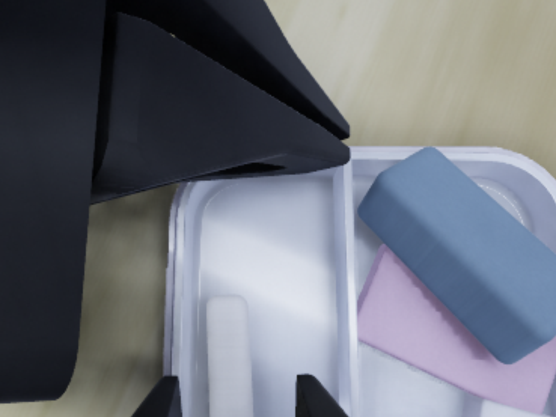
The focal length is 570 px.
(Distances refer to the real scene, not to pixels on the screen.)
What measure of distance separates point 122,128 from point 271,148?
0.036 m

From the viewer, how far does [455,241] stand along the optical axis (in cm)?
11.9

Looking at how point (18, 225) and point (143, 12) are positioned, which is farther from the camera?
point (143, 12)

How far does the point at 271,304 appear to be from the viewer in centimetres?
14.0

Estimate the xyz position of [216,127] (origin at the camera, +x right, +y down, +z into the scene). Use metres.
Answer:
(-0.009, -0.011, 0.077)

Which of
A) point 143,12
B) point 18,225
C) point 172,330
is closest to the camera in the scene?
point 18,225

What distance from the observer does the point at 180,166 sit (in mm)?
69

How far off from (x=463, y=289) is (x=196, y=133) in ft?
0.237

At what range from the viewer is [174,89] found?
6.8cm

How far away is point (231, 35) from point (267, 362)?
3.22 inches

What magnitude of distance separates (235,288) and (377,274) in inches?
1.31

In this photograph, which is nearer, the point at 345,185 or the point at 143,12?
the point at 143,12

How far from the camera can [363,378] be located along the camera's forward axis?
0.139 meters

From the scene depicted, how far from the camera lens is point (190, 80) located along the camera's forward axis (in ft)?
0.235

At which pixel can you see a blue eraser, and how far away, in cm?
(461, 247), 11.8 cm

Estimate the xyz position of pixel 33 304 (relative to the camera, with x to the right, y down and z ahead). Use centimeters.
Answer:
(-2.3, 0.9, 5.2)

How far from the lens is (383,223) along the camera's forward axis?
13.0cm

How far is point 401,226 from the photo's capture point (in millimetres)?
126
